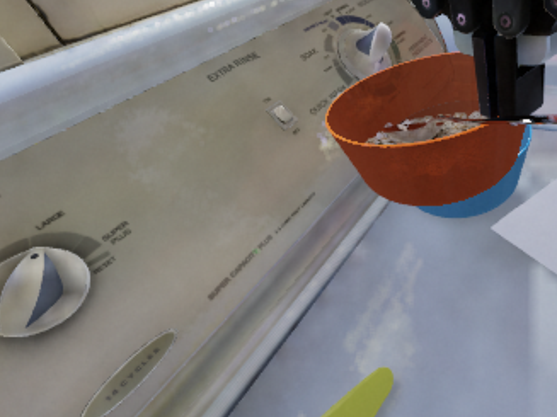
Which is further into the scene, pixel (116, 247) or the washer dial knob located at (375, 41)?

The washer dial knob located at (375, 41).

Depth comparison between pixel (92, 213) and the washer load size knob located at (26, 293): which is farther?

That's pixel (92, 213).

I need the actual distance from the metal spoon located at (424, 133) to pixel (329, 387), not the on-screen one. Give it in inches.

About 5.9 in.

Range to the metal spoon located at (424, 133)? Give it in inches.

6.4 in.

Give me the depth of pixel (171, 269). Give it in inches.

It's roughly 9.0 in from the lens.

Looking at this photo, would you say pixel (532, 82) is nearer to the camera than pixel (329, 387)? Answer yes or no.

yes

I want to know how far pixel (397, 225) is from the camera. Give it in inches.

It's about 9.9 in away.

